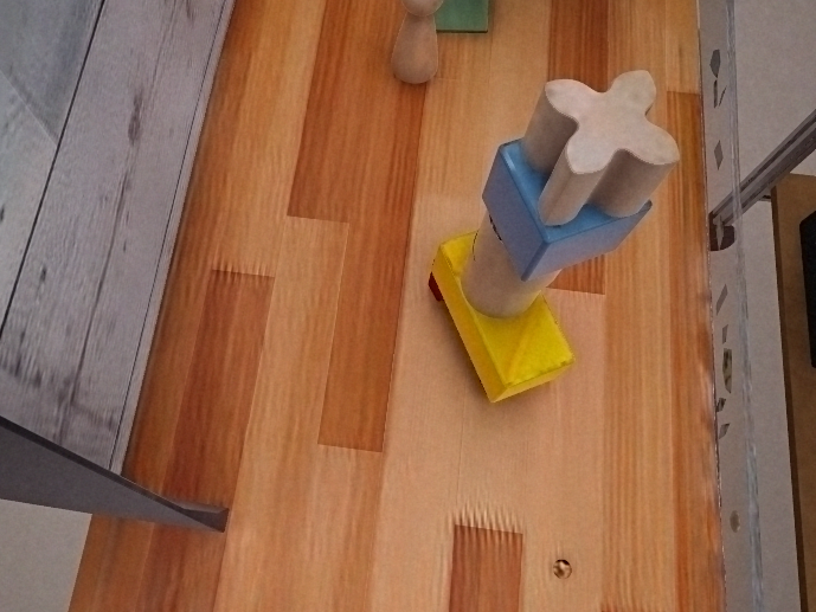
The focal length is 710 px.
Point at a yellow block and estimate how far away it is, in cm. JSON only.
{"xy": [519, 353], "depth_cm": 25.6}
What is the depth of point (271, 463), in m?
0.30
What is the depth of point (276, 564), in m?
0.29
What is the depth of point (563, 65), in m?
0.37
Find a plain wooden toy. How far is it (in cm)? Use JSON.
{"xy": [415, 68], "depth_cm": 35.5}
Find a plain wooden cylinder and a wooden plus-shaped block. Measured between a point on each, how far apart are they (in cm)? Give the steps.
Plain wooden cylinder: at (496, 304), depth: about 24.7 cm
Wooden plus-shaped block: at (628, 153), depth: about 15.3 cm
Difference across the image: about 3.5 cm
Depth difference = 24.7 - 15.3 = 9.4 cm
Straight-line distance = sqrt(difference across the image^2 + depth difference^2) = sqrt(3.5^2 + 9.4^2) = 10.0 cm
